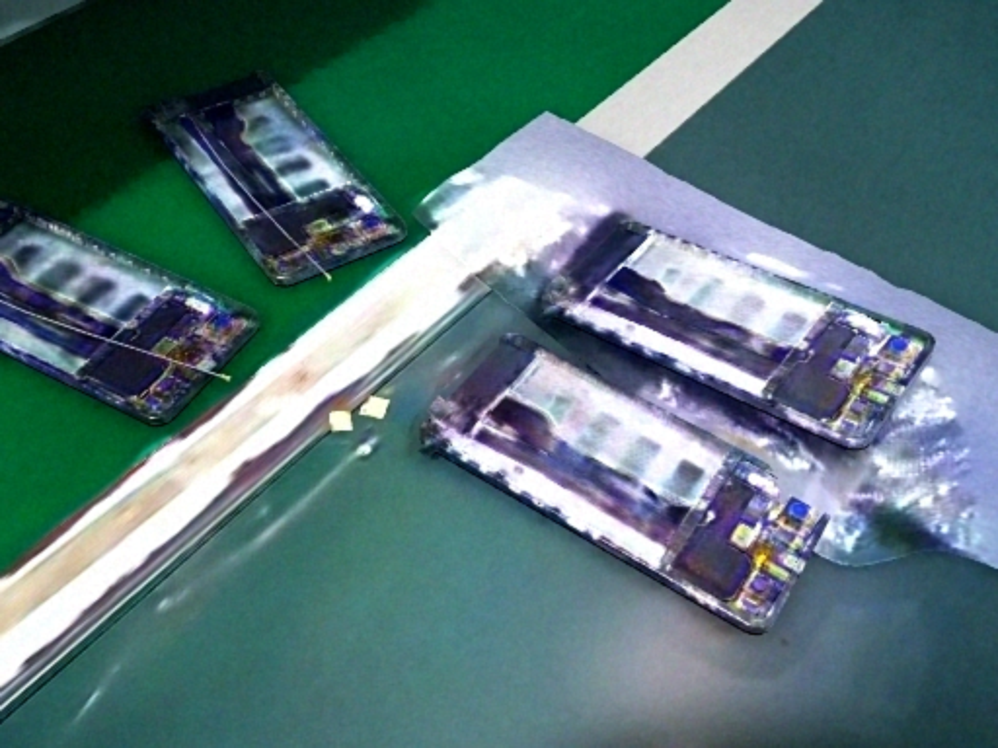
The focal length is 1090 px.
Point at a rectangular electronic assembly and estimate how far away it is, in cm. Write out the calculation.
Location: (726, 563)
Edges: (460, 383), (801, 572)
Size in the image = √((801 - 460)² + (572 - 383)²) = 390 px
Real size ≈ 16.3 cm
Depth = focal length · real size / size in the image = 1090 · 16.3 / 390 = 45.6 cm
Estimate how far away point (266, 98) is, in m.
0.618
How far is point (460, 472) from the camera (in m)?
0.457
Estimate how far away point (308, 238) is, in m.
0.541
